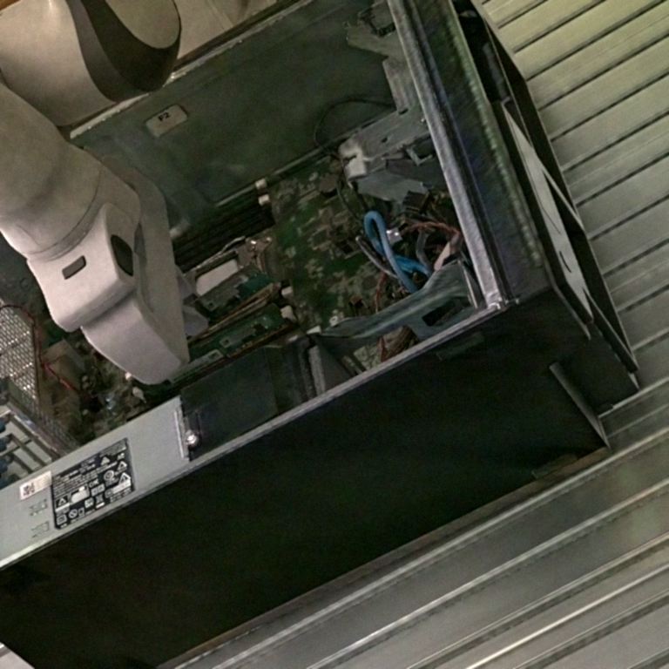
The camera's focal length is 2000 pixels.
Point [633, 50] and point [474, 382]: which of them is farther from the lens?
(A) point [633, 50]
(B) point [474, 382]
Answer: (A) point [633, 50]
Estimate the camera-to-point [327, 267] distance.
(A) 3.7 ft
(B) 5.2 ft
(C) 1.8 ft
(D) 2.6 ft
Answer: (B) 5.2 ft
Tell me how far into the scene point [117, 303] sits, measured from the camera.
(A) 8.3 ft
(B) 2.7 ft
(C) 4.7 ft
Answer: (C) 4.7 ft
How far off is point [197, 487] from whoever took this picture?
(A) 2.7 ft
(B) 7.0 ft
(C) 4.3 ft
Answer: (C) 4.3 ft
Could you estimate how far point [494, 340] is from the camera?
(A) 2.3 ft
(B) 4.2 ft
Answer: (B) 4.2 ft
